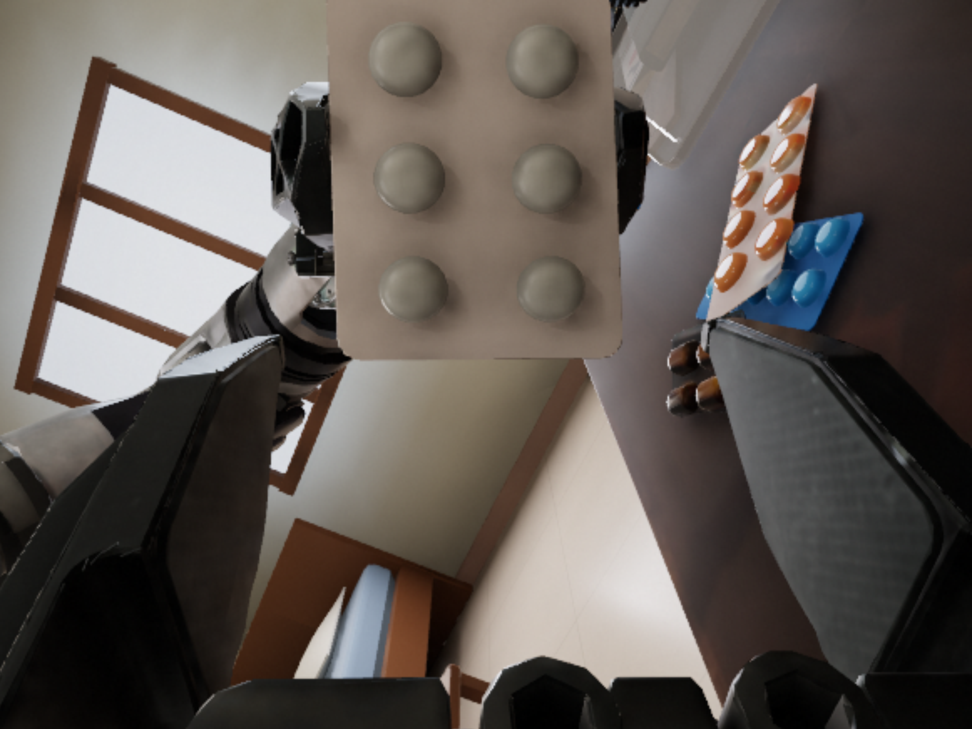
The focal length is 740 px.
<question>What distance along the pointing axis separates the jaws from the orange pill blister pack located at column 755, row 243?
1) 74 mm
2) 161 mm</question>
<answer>2</answer>
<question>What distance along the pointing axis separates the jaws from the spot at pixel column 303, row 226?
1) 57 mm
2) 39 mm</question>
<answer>2</answer>
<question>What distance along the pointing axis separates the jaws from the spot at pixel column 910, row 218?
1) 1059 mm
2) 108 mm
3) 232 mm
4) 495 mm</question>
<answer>2</answer>
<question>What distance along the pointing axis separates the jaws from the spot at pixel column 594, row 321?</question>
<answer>15 mm</answer>
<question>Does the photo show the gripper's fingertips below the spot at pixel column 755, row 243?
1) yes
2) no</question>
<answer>1</answer>
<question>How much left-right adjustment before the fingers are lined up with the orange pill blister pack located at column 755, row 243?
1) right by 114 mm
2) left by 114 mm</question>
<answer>1</answer>
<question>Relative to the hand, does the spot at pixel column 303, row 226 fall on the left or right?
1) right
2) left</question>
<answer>2</answer>
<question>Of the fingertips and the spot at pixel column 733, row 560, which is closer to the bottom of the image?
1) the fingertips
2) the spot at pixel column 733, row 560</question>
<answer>2</answer>
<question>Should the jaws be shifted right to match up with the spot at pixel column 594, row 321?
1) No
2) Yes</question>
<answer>2</answer>
